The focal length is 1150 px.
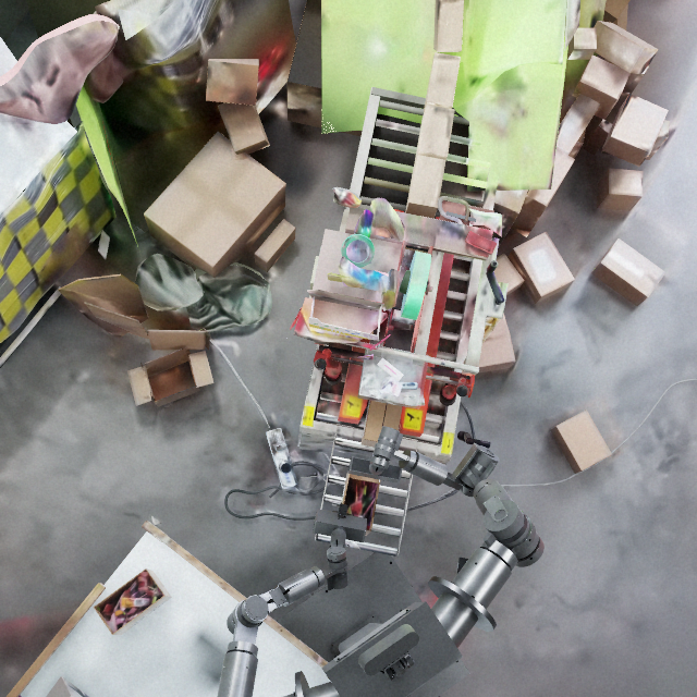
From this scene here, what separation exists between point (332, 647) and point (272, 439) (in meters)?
0.902

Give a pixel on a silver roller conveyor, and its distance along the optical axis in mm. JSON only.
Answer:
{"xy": [393, 510], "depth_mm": 3912}

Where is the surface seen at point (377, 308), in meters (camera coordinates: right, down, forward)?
(0.095, -0.130, 3.766)

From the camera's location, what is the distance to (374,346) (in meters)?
3.743

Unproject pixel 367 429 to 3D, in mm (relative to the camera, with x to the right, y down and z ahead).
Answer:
(64, 271, 3830)

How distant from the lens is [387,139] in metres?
4.288

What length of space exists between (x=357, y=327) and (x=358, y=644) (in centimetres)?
109.7

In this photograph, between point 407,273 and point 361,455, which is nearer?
point 407,273

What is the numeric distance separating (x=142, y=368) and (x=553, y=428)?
5.338 ft

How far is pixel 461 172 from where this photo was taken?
168.50 inches

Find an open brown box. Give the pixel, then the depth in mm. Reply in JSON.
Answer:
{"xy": [182, 378], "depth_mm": 4544}

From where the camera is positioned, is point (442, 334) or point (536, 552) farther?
point (442, 334)

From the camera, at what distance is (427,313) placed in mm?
3838

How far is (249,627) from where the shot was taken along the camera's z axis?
3.322 m

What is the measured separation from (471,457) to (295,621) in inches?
36.20

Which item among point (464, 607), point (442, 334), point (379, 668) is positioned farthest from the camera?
point (442, 334)

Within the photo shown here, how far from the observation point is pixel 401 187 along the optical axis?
4174 mm

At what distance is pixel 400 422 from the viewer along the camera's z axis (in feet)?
12.836

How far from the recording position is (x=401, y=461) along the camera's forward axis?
11.585 feet

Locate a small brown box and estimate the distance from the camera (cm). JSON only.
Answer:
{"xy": [570, 438], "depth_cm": 447.7}
